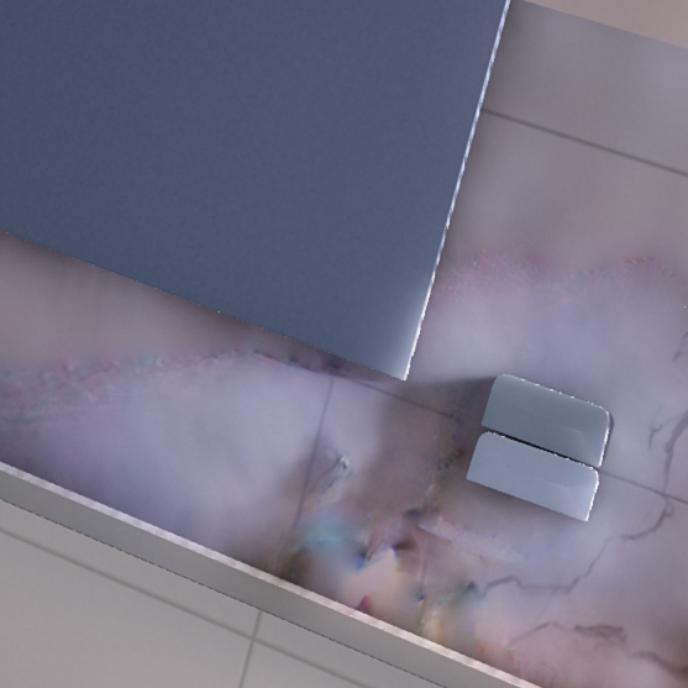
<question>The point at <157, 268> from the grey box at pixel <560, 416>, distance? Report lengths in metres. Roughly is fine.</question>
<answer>0.6 metres</answer>
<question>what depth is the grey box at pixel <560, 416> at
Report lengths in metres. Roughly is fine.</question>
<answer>3.4 metres</answer>
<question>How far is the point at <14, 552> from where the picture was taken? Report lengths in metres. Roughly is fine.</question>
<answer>3.8 metres</answer>
